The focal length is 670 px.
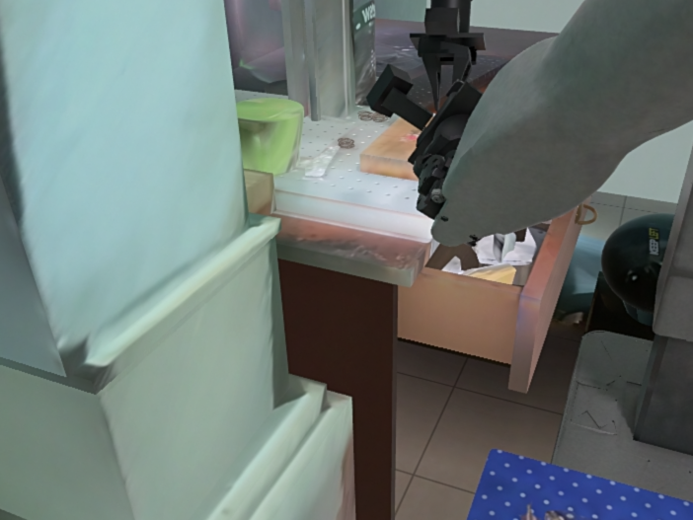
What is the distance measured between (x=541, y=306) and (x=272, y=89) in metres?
0.718

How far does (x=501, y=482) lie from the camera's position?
855mm

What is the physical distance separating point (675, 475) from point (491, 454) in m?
0.394

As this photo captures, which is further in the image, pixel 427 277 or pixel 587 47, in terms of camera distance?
pixel 427 277

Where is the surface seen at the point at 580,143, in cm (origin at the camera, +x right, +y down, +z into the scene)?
(15.3, -7.6, 42.9)

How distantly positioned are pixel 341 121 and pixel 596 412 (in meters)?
0.695

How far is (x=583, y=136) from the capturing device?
0.422 metres

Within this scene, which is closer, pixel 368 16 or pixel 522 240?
pixel 522 240

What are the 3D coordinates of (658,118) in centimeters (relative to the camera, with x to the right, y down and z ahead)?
(18.3, -8.2, 38.4)

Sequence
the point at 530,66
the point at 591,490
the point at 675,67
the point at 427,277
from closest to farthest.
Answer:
the point at 675,67, the point at 530,66, the point at 427,277, the point at 591,490

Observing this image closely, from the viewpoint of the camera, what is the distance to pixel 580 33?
1.280 ft

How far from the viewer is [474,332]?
777 millimetres

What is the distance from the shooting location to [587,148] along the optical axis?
43.0 centimetres

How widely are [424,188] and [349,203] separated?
0.251 m

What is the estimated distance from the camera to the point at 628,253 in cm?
148.1

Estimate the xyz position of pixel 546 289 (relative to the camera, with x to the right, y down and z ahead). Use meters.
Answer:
(0.223, 0.033, 0.731)

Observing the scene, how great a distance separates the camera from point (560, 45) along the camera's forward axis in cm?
41.3

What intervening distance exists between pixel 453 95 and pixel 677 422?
2.451ft

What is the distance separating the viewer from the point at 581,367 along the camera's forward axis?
1309 millimetres

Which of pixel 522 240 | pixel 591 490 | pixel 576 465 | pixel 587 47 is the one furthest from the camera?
pixel 576 465

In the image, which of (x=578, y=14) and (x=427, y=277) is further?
(x=427, y=277)

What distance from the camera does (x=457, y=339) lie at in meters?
0.793

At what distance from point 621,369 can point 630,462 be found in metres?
0.248
